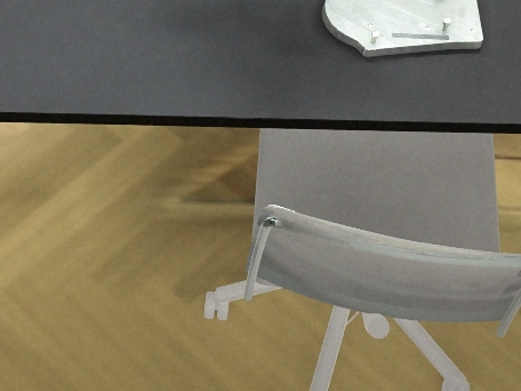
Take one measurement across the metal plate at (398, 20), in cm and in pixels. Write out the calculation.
Actual size ≈ 28.6 cm
Edges: (322, 14), (477, 2)
Size in the image = √((477 − 322)² + (14 − 2)²) = 155 px
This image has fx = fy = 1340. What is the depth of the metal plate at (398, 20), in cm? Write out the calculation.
Distance from the camera = focal length × actual size / size in the image = 1340 × 28.6 / 155 = 247.3 cm
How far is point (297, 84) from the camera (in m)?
2.289
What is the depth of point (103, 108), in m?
2.234
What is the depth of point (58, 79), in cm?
226.6
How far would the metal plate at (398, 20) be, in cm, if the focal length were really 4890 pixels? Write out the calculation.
Distance from the camera = focal length × actual size / size in the image = 4890 × 28.6 / 155 = 902.3 cm
